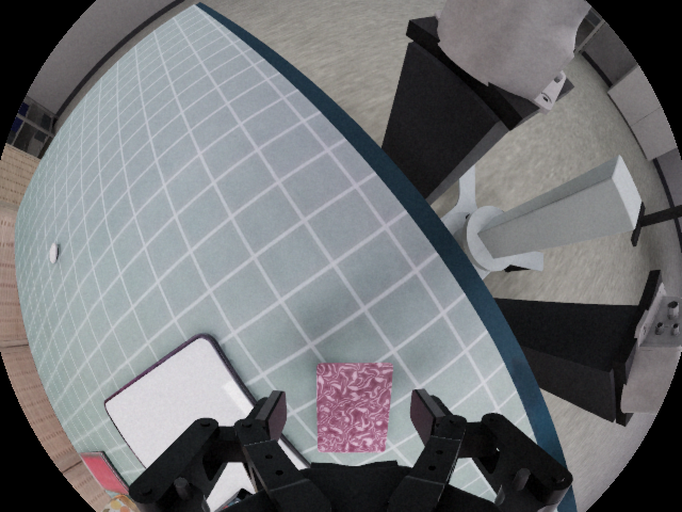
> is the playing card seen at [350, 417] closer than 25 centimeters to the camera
yes
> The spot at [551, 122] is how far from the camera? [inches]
38.2
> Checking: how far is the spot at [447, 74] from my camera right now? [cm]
19.7
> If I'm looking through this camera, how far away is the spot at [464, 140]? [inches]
9.8
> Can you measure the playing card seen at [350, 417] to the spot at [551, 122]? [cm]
184.2
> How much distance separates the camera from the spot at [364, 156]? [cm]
18.3
